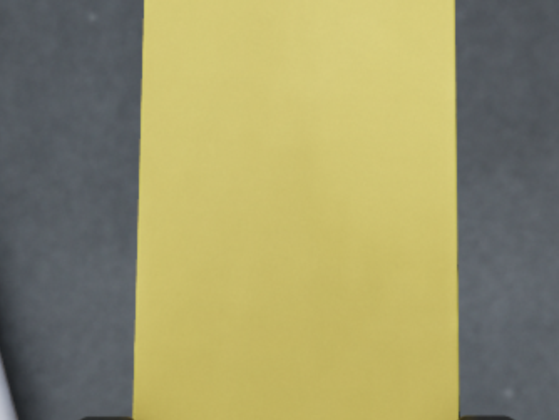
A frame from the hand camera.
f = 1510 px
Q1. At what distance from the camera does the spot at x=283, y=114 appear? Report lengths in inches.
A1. It's about 4.6in away.

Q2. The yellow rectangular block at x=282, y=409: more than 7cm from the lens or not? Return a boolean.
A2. true

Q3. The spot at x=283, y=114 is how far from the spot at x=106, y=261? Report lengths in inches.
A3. Close to 4.7in.

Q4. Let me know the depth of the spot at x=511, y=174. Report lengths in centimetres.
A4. 22.3cm.

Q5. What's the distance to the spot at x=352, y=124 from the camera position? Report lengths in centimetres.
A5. 11.7cm, roughly.

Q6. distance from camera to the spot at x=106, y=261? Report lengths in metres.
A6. The depth is 0.233m.

